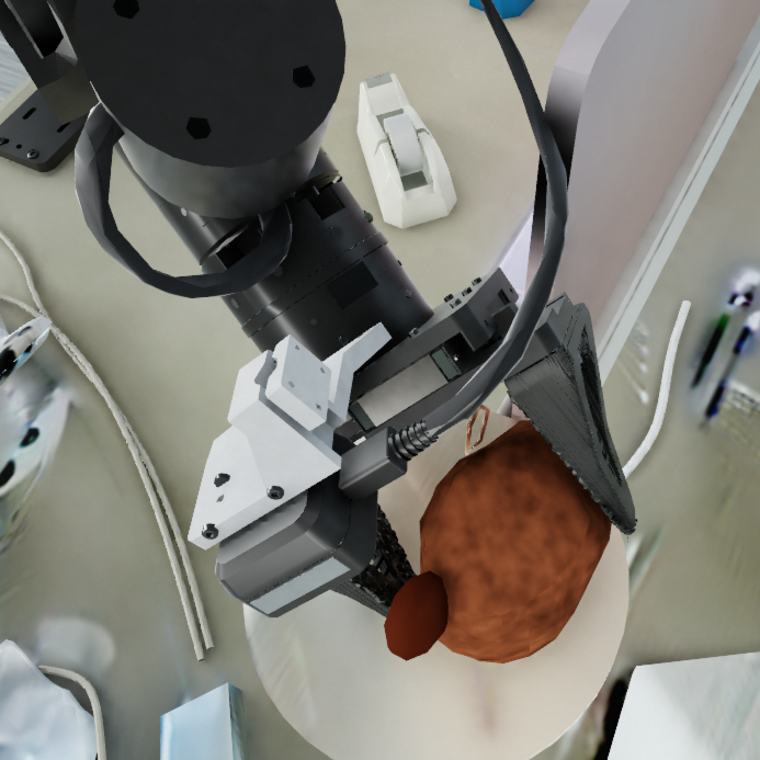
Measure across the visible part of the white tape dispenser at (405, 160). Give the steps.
Real span ≈ 12.7 cm
Opposite edges: (379, 75), (424, 222)
Span in pixels = √((424 - 379)² + (222 - 75)²) = 154 px
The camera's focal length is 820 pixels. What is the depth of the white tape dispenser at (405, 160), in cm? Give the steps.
Depth = focal length · real span / span in pixels = 820 · 12.7 / 154 = 67.6 cm
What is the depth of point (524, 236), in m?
0.626
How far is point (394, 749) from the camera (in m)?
0.325
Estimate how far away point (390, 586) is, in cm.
31.7
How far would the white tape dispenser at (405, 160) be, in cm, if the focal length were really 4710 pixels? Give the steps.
Depth = focal length · real span / span in pixels = 4710 · 12.7 / 154 = 388.4 cm
